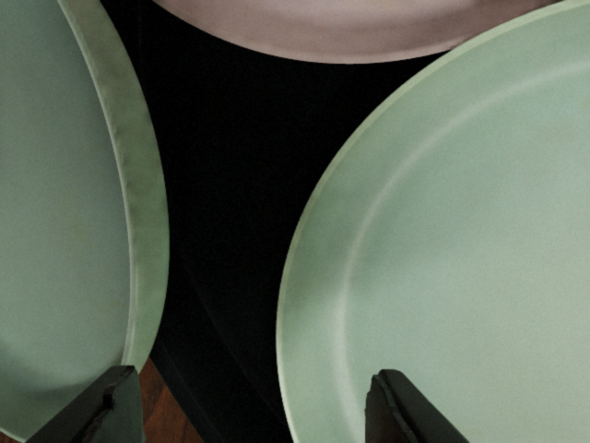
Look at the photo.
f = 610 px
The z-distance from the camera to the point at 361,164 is 6.4 in.
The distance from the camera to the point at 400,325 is 7.0 in.
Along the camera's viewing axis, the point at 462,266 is 6.6 in out.
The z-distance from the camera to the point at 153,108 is 8.1 in.
